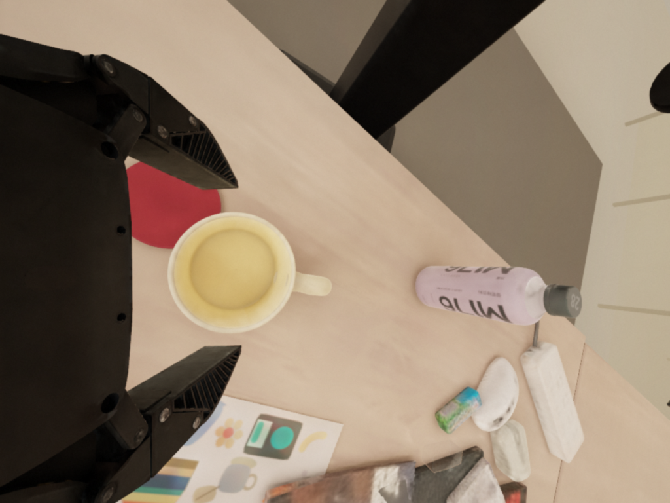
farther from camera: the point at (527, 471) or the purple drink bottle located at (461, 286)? the point at (527, 471)
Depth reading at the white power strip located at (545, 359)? 45.0 centimeters
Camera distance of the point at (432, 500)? 34.5 centimeters
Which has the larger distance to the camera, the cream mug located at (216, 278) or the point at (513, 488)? the point at (513, 488)
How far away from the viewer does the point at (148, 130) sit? 9.3 centimeters
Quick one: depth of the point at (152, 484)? 21.8 centimeters
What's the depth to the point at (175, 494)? 22.5 centimeters
